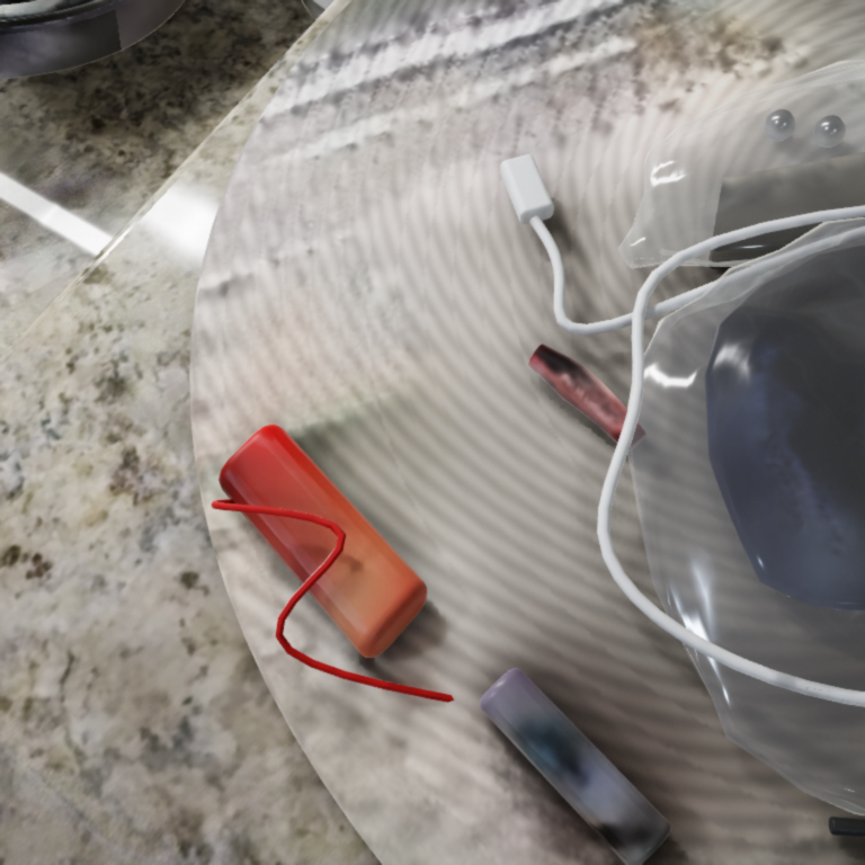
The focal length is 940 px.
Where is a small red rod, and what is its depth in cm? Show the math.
Location: (565, 382)
Endpoints: (569, 403), (595, 375)
Size in the image = √((595 - 569)² + (403 - 375)²) = 38 px
Physical size ≈ 1.1 cm
Distance from the camera = focal length × physical size / size in the image = 940 × 1.1 / 38 = 27.2 cm
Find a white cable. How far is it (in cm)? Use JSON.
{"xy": [518, 180], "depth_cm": 29.4}
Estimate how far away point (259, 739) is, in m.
0.25
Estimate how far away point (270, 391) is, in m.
0.29
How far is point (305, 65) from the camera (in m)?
0.35
